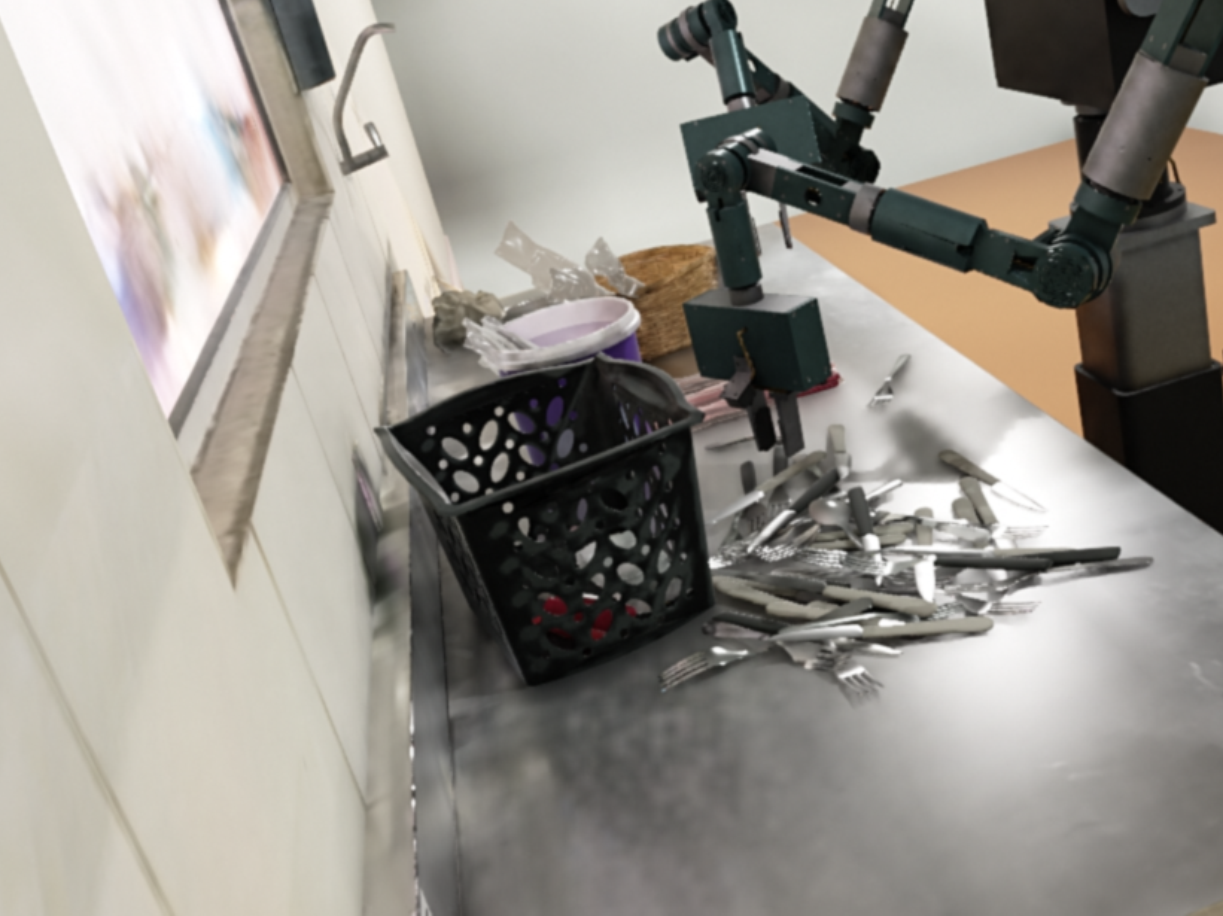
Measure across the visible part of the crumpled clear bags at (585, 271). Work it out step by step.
Physical span ≈ 21.3 cm
Endpoints: (494, 253), (640, 282)
Span in the image = sqrt((640 - 494)^2 + (282 - 253)^2) = 149 px
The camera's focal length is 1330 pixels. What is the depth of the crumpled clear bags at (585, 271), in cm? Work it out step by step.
Distance from the camera = focal length * physical span / span in the image = 1330 * 21.3 / 149 = 190.1 cm
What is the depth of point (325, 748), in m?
0.80
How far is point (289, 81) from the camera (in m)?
1.77
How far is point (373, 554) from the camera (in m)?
1.20
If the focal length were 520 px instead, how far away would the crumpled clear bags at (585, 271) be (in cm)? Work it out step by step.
Distance from the camera = focal length * physical span / span in the image = 520 * 21.3 / 149 = 74.3 cm
